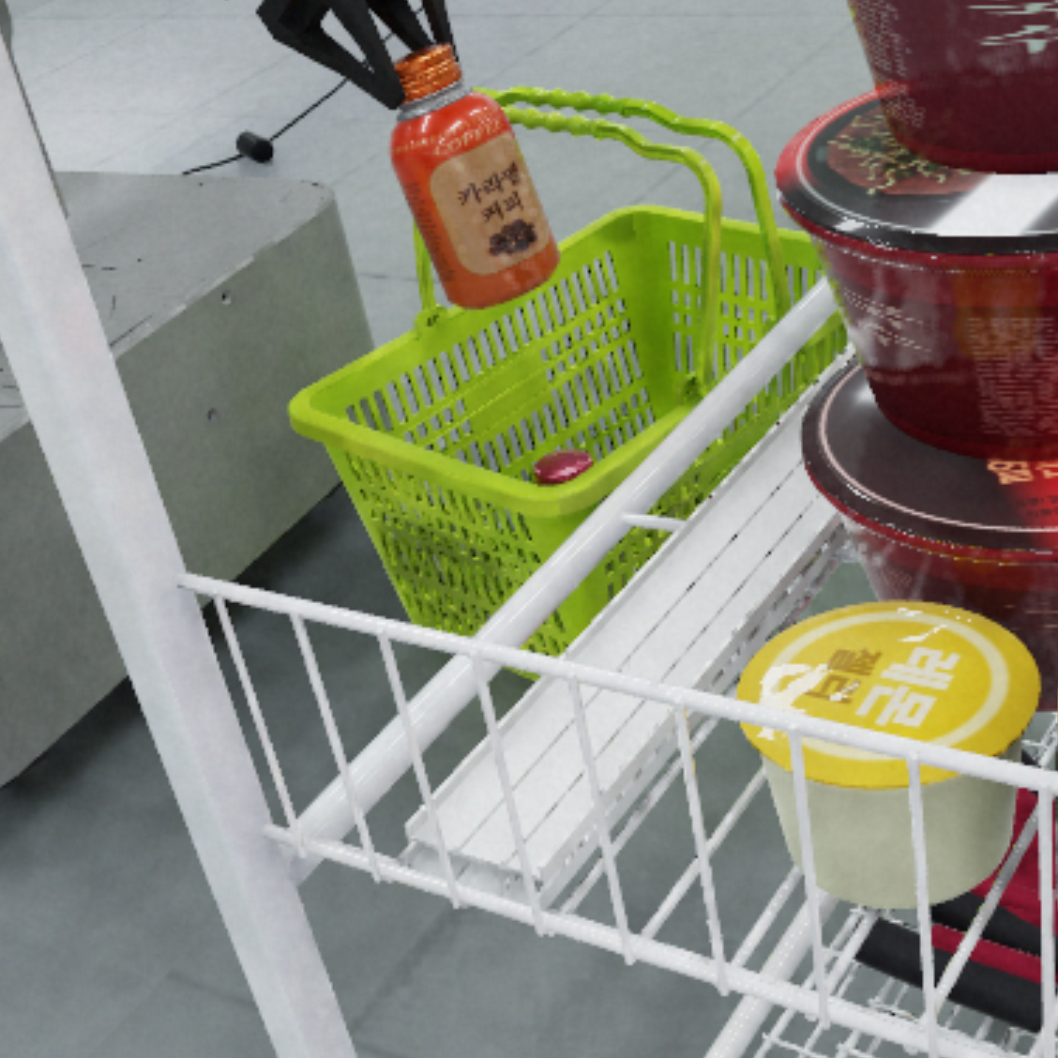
Which is farther away in this picture, the orange bottle seen at (451,153) or the snack rack?
the orange bottle

Range to the green basket seen at (640,240), in inches?
51.0 in

How far is the green basket seen at (640,240) away from the orange bottle seen at (451,153), in inches?
16.5 in

I'd like to know the width of the orange bottle seen at (451,153). (Unit: inches)
2.6 in

Sanity check: how long is the orange bottle seen at (451,153) really, in inches?
4.3 in

